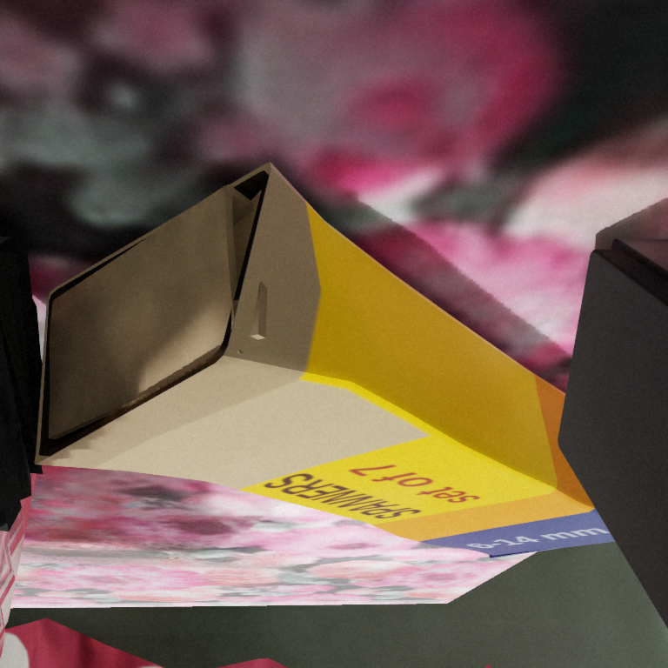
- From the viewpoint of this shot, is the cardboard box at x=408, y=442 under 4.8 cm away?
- Nope.
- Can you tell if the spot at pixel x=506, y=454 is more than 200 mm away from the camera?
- Nope.
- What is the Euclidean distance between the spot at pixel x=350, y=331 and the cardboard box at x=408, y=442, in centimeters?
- Around 1.9 cm.
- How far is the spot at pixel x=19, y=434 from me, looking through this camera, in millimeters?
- Around 74 mm.
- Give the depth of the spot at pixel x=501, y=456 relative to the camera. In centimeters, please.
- Around 8.7 cm.
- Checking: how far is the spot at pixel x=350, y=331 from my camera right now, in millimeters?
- Around 69 mm.
